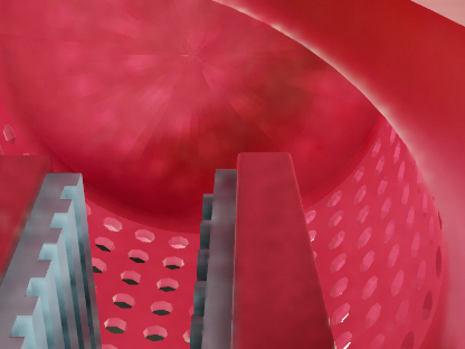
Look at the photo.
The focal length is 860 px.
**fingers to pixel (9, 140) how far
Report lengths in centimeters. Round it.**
5 centimeters

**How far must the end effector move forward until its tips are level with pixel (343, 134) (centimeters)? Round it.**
4 centimeters

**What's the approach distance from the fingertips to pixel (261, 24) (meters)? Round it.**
0.04 meters

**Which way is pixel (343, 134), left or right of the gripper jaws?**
right

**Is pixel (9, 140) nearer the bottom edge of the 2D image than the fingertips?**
no

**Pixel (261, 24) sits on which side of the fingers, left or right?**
right

